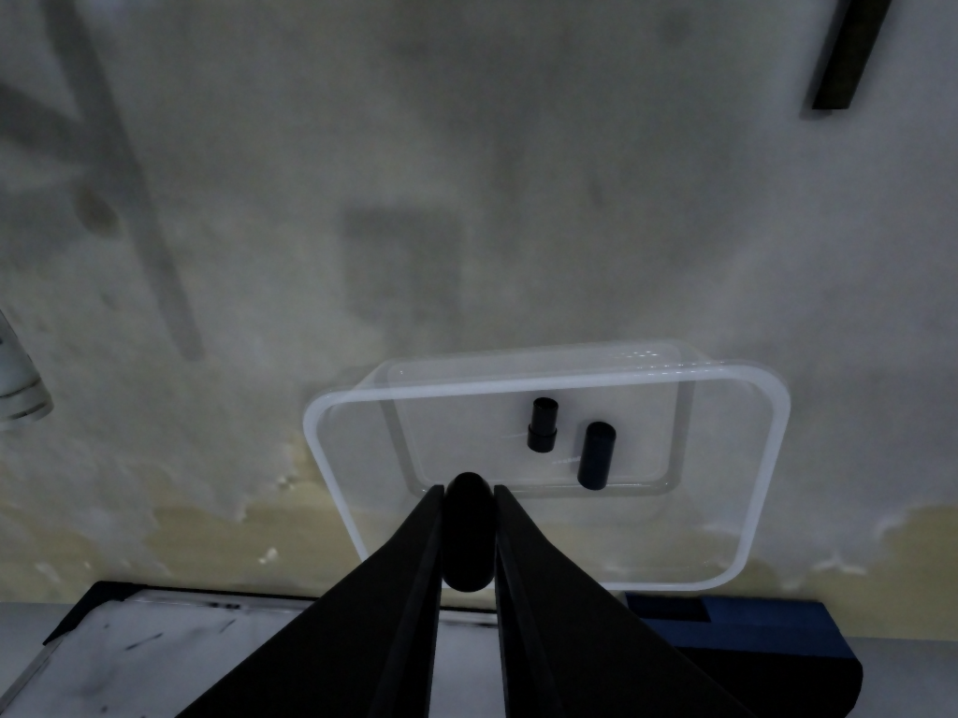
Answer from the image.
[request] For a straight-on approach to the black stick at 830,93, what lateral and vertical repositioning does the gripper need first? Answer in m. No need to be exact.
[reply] right 0.11, then up 0.11
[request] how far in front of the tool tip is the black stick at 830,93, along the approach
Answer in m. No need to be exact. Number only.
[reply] 0.05
